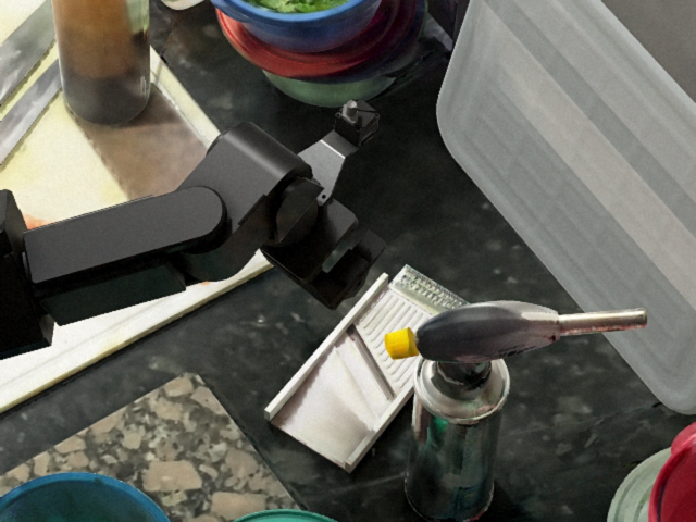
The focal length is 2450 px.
Point (392, 508) appears at a camera distance of 6.7 ft.
Looking through the camera, the blow torch at (458, 451) is about 6.3 ft away.
Point (152, 312) lies at roughly 6.9 ft from the camera.
The range from the camera to the blue bowl at (278, 24) is 6.8 ft.
The estimated depth of the brown bottle at (110, 46) from the camera is 6.9 ft.
In camera coordinates, point (397, 246) has a depth of 7.1 ft.
The z-distance from the camera to point (361, 357) is 6.9 ft.
From the look of it, point (1, 464) is 6.7 ft from the camera.
